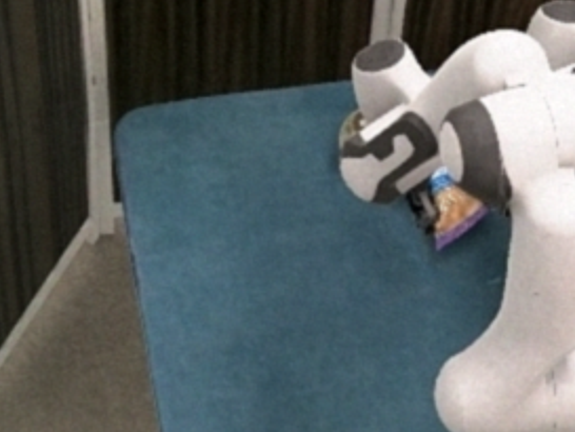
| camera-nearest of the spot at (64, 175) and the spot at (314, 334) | spot at (314, 334) |
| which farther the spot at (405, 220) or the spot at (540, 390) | spot at (405, 220) |
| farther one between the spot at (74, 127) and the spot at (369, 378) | spot at (74, 127) |
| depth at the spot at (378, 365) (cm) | 278 |
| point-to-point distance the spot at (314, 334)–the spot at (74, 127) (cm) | 85 |
